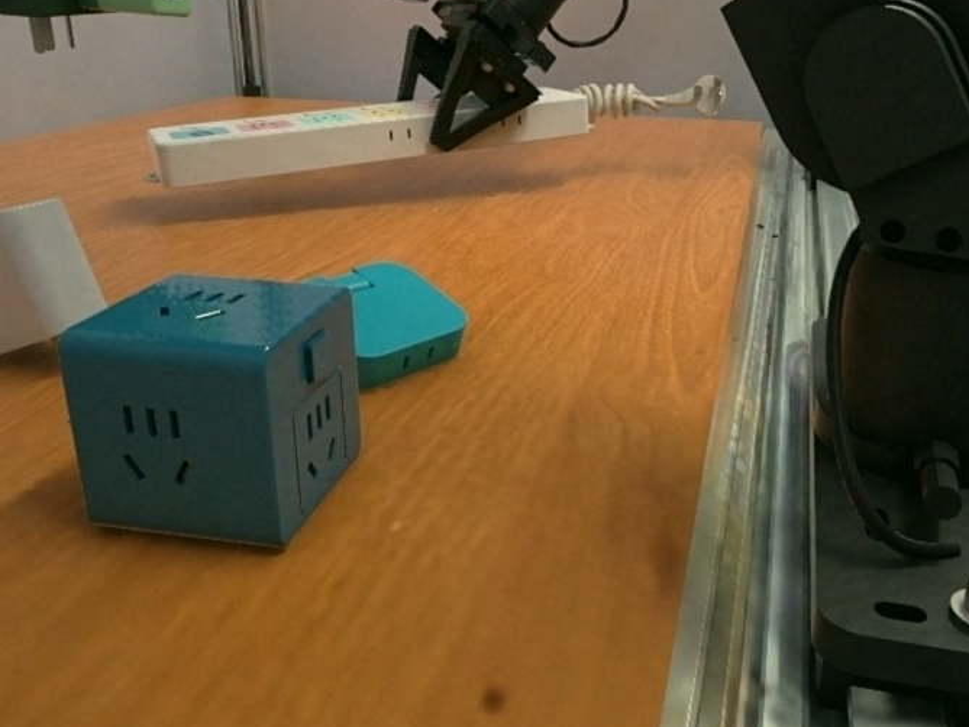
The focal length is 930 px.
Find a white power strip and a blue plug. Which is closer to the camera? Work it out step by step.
White power strip: pixel (175, 152), depth ~ 57.4 cm
Blue plug: pixel (181, 388), depth ~ 24.2 cm
Depths: 24.2 < 57.4
Answer: blue plug
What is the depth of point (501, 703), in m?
0.206
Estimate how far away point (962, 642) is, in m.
0.192
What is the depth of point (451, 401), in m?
0.352
